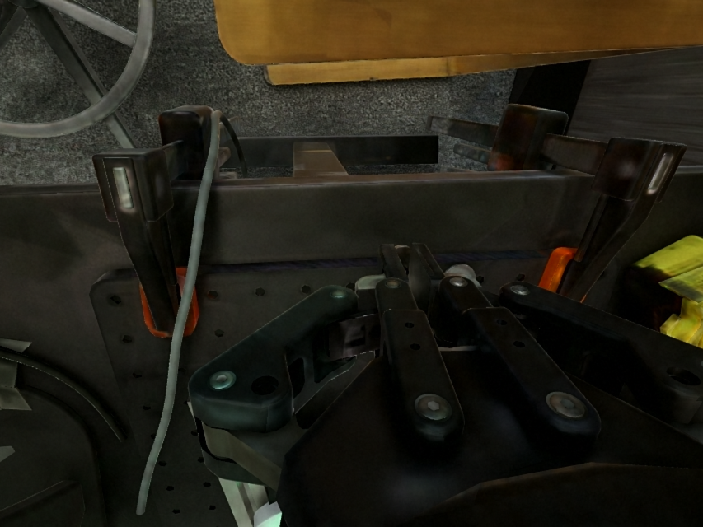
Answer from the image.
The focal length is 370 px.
**I want the one farther from the camera, the surface at (x=665, y=493) or the clamp at (x=540, y=146).**
The clamp at (x=540, y=146)

**How far away does the surface at (x=8, y=288) sit from the point where this was shot?**
7.7 inches

**Nearer to camera: the surface at (x=317, y=53), or the surface at (x=168, y=316)?**
The surface at (x=168, y=316)

**Depth reading at the surface at (x=508, y=151)?**
10.6 inches

**Is the surface at (x=624, y=496) further away from the camera than the surface at (x=697, y=380)? Answer yes or no.**
No

